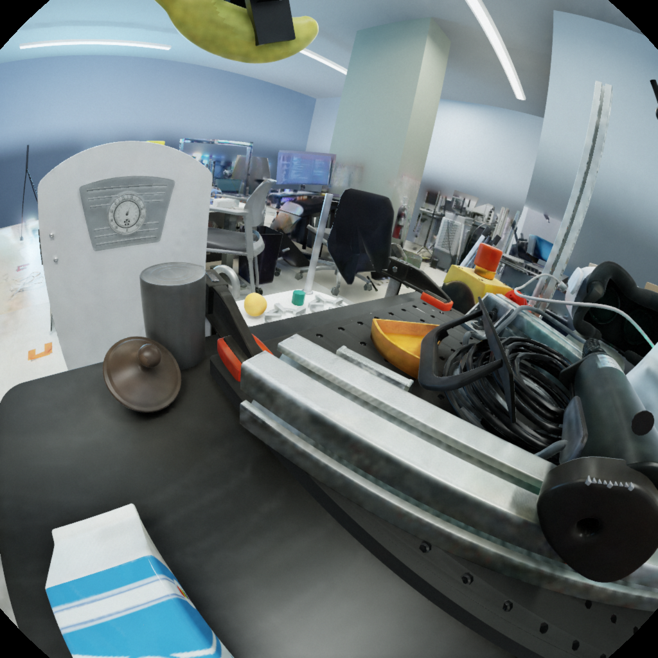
the black bracket at column 431, row 369 observed depth:
0.17 metres.
pixel column 432, row 490/the grey cylinder at column 174, row 311 closer to camera:
Pixel column 432, row 490.
sensor-to-brown round lid at column 137, row 365 distance:
0.14 metres.
the grey cylinder at column 174, row 311 to the brown round lid at column 137, row 365 dist:
0.04 metres.
distance camera to pixel column 374, row 493:
0.10 metres.
closer to viewer pixel column 389, row 286 vs pixel column 40, row 498:
Pixel column 40, row 498.
dist pixel column 156, row 507 to the black bracket at column 431, row 369:
0.17 metres.
